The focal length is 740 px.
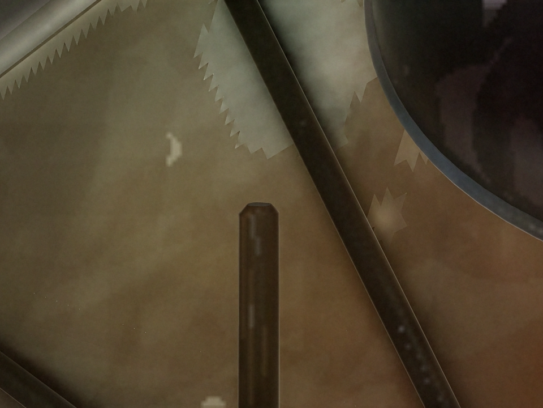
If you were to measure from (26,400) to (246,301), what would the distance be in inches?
4.91

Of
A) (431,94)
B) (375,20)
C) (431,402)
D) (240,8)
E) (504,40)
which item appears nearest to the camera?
(504,40)

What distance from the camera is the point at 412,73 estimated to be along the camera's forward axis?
113mm

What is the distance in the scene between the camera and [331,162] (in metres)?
0.17

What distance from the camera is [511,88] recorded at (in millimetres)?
89

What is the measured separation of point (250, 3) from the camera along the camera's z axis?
180 mm

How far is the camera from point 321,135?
0.17 metres

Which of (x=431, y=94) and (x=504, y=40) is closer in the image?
(x=504, y=40)

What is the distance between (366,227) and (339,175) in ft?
0.04

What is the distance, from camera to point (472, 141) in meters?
0.10

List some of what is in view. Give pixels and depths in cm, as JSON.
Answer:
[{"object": "brown chopstick", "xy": [261, 382], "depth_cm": 10.1}]

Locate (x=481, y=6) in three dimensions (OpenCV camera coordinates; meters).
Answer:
(0.025, -0.023, 0.088)

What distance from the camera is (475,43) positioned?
92mm

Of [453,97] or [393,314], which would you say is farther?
[393,314]

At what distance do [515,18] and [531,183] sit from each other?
0.88 inches

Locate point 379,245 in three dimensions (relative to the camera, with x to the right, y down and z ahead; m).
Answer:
(0.025, 0.009, 0.168)

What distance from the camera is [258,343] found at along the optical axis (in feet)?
0.33

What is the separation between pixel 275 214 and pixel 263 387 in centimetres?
2.4
